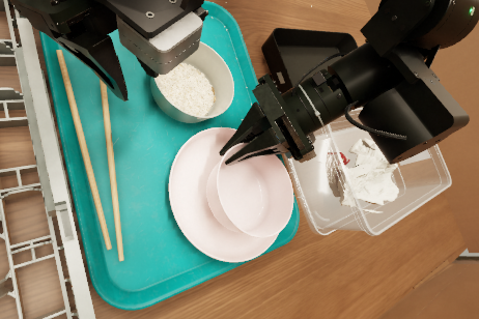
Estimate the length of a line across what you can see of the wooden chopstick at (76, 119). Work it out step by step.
True span ≈ 24.1 cm
Edges: (59, 49), (109, 249)
Span in the image = sqrt((109 - 59)^2 + (249 - 49)^2) = 206 px
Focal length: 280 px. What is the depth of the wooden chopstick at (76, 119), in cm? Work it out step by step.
Depth = focal length * true span / span in the image = 280 * 24.1 / 206 = 32.8 cm
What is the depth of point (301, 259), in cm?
44.7
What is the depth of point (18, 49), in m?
0.269
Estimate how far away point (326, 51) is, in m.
0.649
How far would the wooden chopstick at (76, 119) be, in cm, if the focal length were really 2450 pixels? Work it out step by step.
Depth = focal length * true span / span in the image = 2450 * 24.1 / 206 = 286.6 cm
